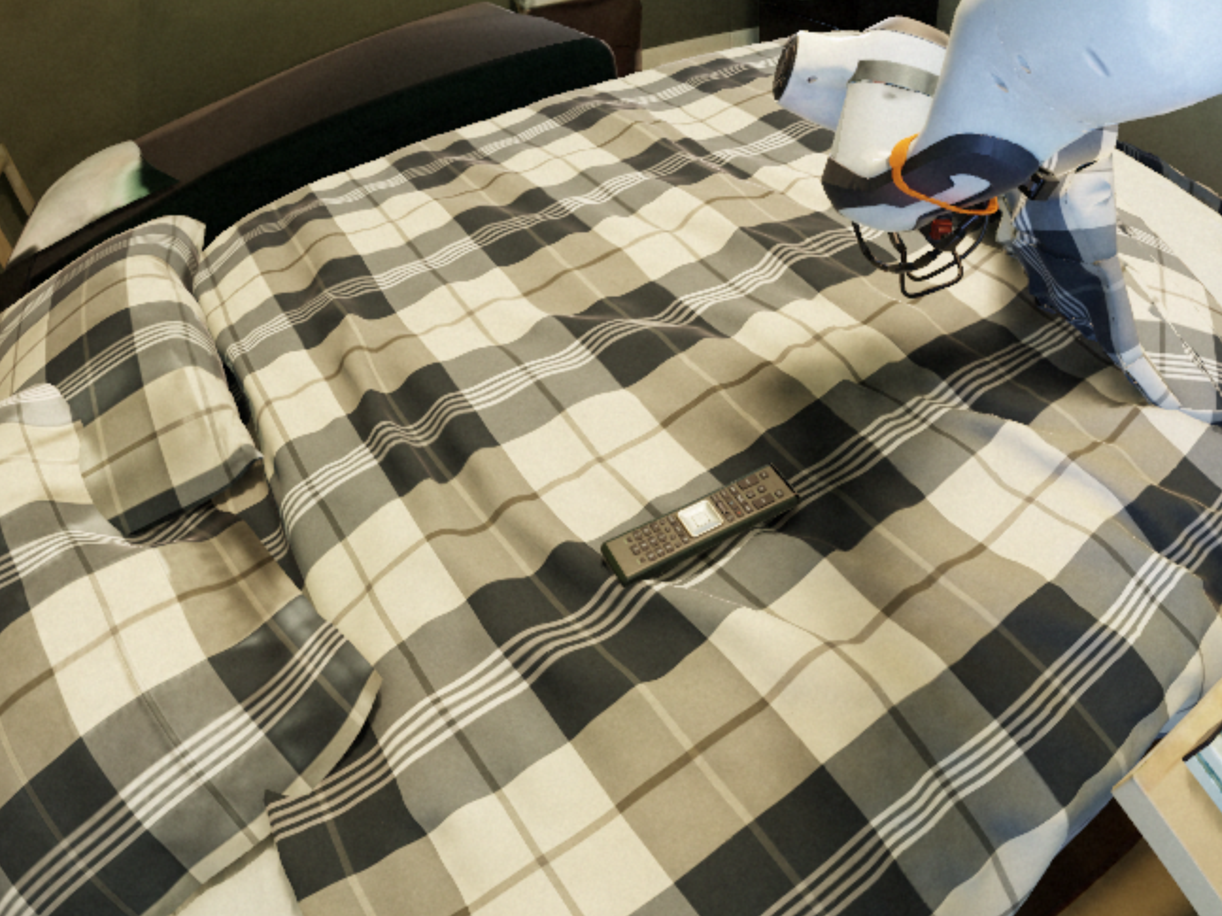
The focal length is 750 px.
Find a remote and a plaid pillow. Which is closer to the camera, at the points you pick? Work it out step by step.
Remote: at (688, 524), depth ≈ 68.2 cm
Plaid pillow: at (163, 384), depth ≈ 77.7 cm
Depths: 68.2 < 77.7
Closer to the camera: remote
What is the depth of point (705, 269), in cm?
96.3
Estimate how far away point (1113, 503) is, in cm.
67.7
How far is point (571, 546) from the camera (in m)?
0.695
